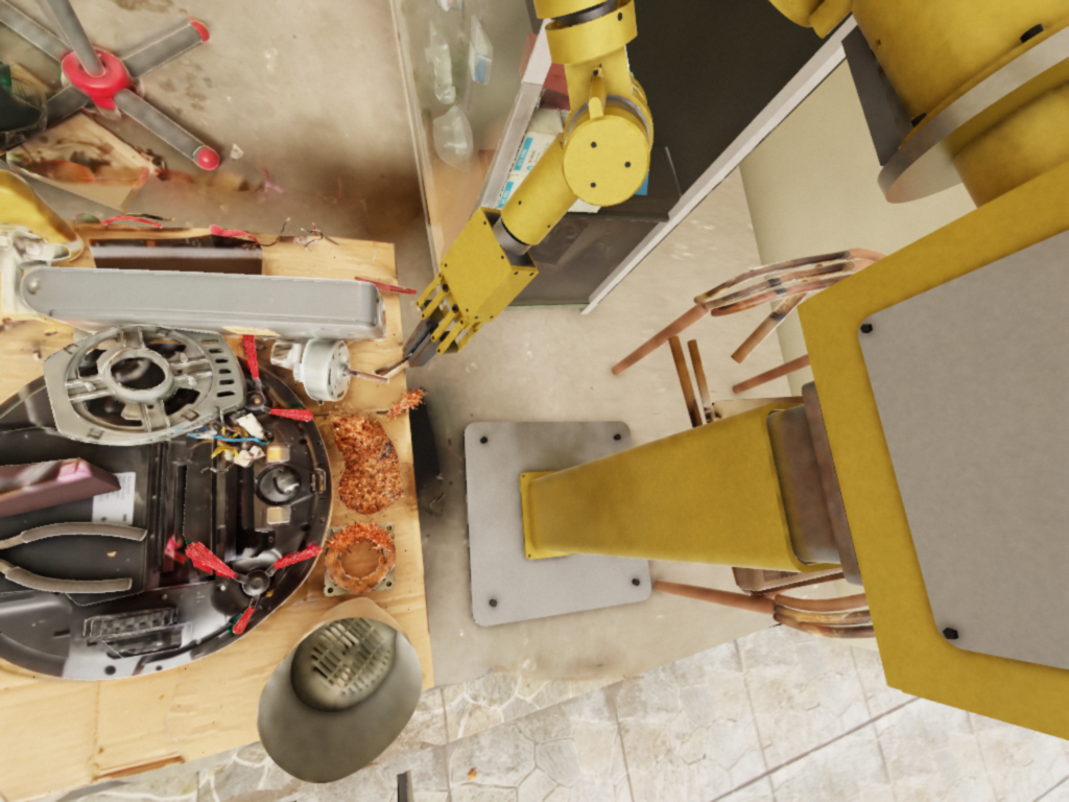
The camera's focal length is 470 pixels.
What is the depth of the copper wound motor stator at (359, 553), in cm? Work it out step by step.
Real size ≈ 7.8 cm
Opposite edges: (358, 523), (361, 593)
Apparent size = √((361 - 358)² + (593 - 523)²) = 70 px
Distance from the camera = focal length × real size / apparent size = 470 × 7.8 / 70 = 52.4 cm
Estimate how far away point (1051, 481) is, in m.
0.260
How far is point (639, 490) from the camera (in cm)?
66.0
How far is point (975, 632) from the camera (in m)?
0.292
